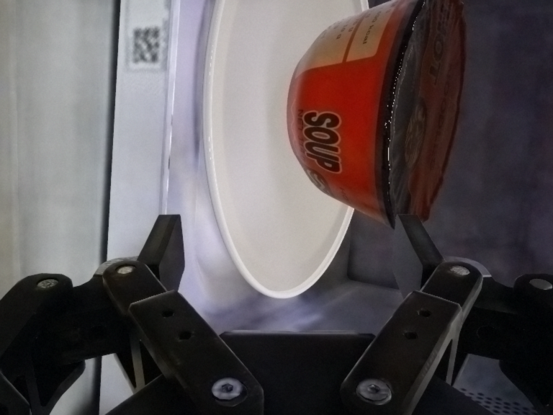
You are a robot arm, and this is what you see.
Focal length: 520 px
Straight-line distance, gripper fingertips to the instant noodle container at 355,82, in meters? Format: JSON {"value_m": 0.105}
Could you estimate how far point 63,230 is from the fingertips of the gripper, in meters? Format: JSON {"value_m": 0.108}
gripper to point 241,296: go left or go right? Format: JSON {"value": "left"}
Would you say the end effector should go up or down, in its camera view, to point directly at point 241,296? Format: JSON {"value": "down"}
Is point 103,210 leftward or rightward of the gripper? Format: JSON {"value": "left"}
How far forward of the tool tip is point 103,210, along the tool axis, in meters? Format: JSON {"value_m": 0.062}
